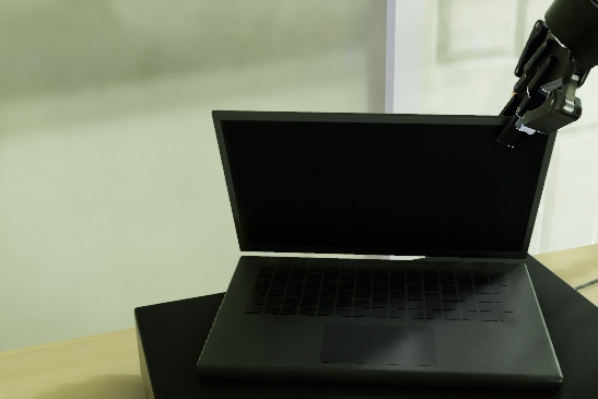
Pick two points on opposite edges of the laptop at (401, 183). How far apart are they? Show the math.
Actual size ~ 33.8 cm
Endpoints: (225, 179), (543, 188)
Size in the image = sqrt((543 - 225)**2 + (188 - 179)**2) = 318 px
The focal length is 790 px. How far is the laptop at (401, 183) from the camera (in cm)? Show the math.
Distance from the camera = focal length * actual size / size in the image = 790 * 33.8 / 318 = 84.0 cm
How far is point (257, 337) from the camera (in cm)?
78.1
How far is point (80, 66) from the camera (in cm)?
148.8
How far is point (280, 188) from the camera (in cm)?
85.6
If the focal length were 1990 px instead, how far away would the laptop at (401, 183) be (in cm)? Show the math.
Distance from the camera = focal length * actual size / size in the image = 1990 * 33.8 / 318 = 211.5 cm
